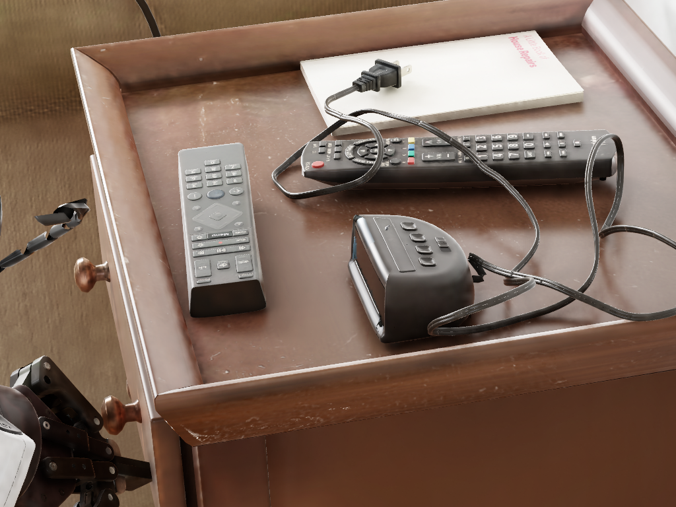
the black cable at pixel (379, 79) distance from the black electronic gadget at pixel (408, 286): 0.33 metres
direct distance the dark grey remote at pixel (221, 172)–the surface at (430, 181): 0.14 metres
the surface at (260, 97) / the surface at (218, 193) distance: 0.21 metres
estimated depth of the black electronic gadget at pixel (408, 286): 1.16 metres
direct distance the surface at (484, 419)–the surface at (451, 189): 0.22 metres
depth diff the surface at (7, 253) - the surface at (484, 419): 0.69 metres
distance between the surface at (461, 154) and the surface at (7, 253): 0.67 metres
camera-to-dark grey remote at pixel (221, 172) distance: 1.33 metres
